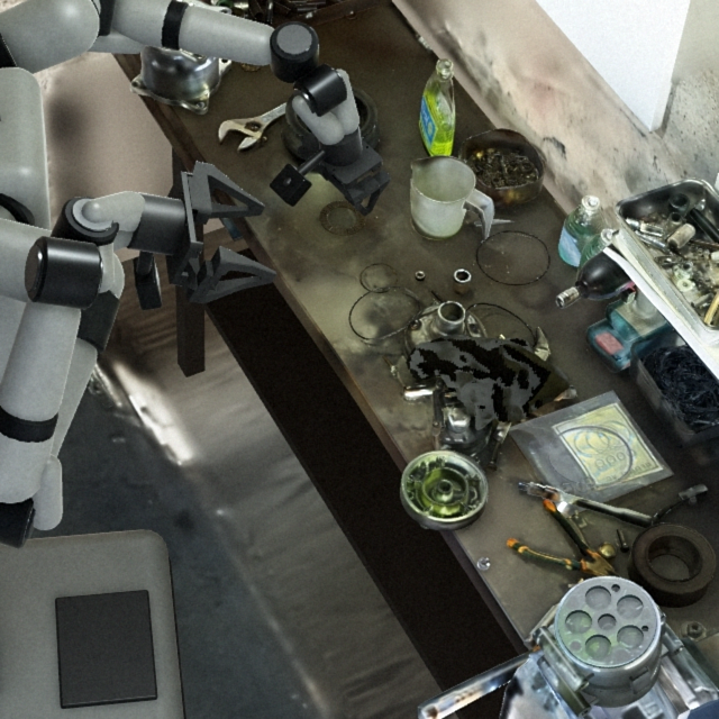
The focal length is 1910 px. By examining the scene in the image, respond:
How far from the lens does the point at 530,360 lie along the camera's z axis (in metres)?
2.441

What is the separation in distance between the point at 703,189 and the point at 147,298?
74.4cm

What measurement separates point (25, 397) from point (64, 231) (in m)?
0.164

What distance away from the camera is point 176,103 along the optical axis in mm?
2816

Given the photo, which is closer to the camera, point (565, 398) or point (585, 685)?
point (585, 685)

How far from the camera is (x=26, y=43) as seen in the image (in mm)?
2204

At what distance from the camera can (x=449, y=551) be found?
308.8 cm

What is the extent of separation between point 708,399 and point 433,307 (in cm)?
38.4

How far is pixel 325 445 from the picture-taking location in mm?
3208

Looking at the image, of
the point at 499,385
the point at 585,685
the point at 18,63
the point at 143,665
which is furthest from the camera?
the point at 143,665

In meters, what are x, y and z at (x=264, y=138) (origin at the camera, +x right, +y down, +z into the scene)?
(-0.138, -0.321, 2.775)

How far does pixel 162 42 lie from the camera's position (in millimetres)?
2502

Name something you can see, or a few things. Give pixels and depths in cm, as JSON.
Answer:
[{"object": "crumpled rag", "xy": [502, 384], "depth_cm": 245.5}]

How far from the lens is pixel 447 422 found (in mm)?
2436

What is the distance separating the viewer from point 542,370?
2.453m

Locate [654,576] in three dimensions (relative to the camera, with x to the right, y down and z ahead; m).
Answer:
(0.356, 0.262, 2.305)

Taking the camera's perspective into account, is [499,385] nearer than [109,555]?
Yes

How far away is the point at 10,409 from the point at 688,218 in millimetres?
903
